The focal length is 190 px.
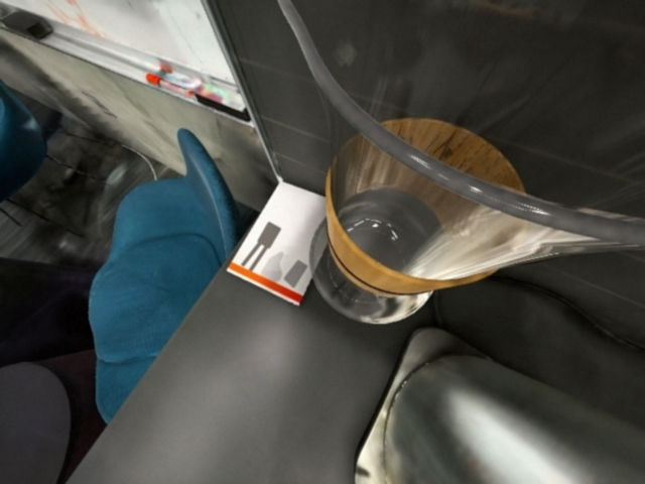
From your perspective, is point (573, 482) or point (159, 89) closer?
point (573, 482)

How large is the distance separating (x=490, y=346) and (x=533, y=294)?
0.081 meters

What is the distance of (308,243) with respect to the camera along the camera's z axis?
242mm

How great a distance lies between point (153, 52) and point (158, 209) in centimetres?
50.5

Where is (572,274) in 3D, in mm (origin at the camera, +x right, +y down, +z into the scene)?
(229, 30, 173)

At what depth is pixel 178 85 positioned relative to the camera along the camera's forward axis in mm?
420

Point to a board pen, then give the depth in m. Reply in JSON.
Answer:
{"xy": [187, 93], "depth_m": 0.397}

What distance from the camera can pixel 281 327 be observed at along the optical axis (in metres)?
0.215

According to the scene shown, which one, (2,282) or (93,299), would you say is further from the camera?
(2,282)

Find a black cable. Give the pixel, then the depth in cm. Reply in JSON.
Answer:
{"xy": [618, 340], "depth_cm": 19.0}

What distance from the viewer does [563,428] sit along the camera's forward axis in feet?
0.278

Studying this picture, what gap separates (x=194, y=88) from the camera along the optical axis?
0.414 metres

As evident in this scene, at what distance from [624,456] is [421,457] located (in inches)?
3.39

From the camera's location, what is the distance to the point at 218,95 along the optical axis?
36.9 cm

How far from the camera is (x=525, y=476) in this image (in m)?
0.076

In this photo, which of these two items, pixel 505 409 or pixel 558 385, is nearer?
pixel 505 409

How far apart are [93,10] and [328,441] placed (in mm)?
861

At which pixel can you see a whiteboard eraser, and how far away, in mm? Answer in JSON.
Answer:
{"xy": [14, 21], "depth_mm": 510}

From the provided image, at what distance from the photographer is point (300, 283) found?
0.226 meters

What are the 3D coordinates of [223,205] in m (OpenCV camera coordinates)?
(-0.183, -0.068, 0.349)
